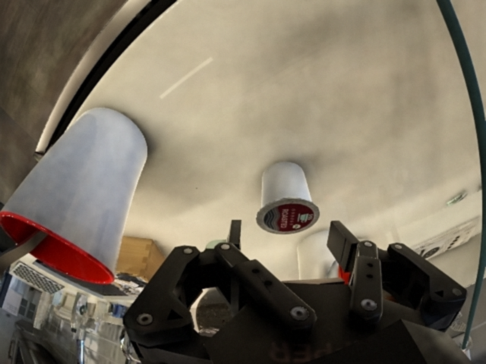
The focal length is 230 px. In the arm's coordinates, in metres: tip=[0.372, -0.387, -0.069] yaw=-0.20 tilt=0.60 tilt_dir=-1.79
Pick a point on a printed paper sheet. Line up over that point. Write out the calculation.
Printed paper sheet: at (449, 239)
Going straight down, the gripper lands at: (282, 216)
Gap right in the picture ~ 0.384 m
Gap up in the picture ~ -0.158 m
Picture right, in the arm's axes = (cos(yaw), sin(yaw)) = (cos(-0.20), sin(-0.20)) = (0.980, -0.199)
Picture up, in the arm's axes = (-sin(yaw), cos(yaw)) = (0.199, 0.980)
Move = gap right * picture right + gap up * picture up = 0.384 * (0.980, -0.199) + (-0.158) * (0.199, 0.980) = (0.345, -0.231) m
Target = tip + move = (0.372, -0.387) + (0.345, -0.231) = (0.717, -0.618) m
Length of the move = sqrt(0.345**2 + (-0.231)**2) = 0.415 m
Lined up already (within 0.02 m)? 0.415 >= 0.02, so no
